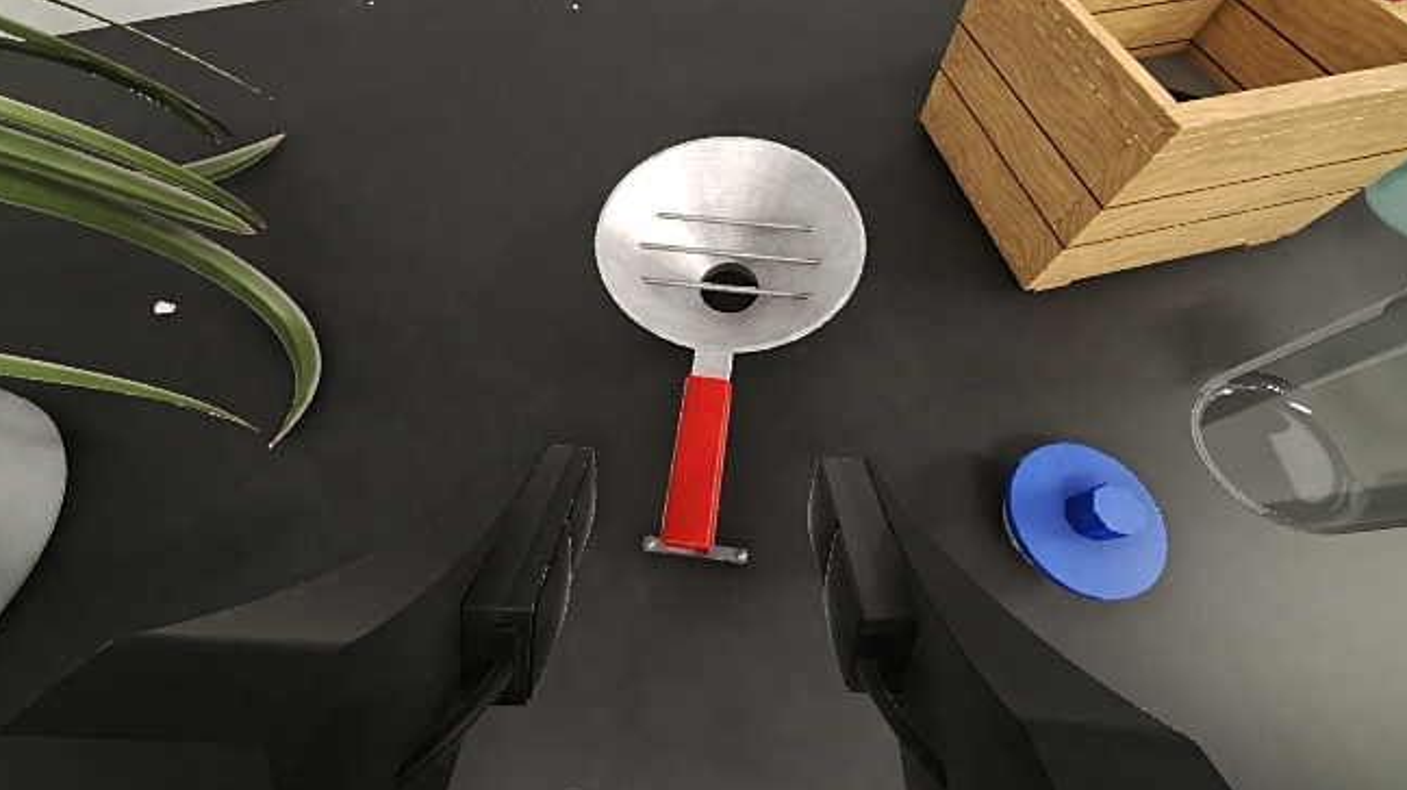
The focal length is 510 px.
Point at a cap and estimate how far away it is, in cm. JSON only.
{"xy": [1082, 548], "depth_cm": 18.1}
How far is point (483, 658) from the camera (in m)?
0.072
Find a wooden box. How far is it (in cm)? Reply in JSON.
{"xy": [1232, 59], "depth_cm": 27.9}
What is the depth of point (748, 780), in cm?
17.1
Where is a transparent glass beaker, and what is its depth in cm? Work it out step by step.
Position in the image: (1336, 409)
Edge pixels: (1368, 306), (1392, 529)
Apparent size = sqrt((1392 - 1368)^2 + (529 - 306)^2) = 224 px
Real size: about 7.7 cm
Depth = focal length * real size / apparent size = 510 * 7.7 / 224 = 17.5 cm
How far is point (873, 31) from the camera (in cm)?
36.7
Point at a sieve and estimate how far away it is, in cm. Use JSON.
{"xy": [806, 270], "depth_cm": 23.2}
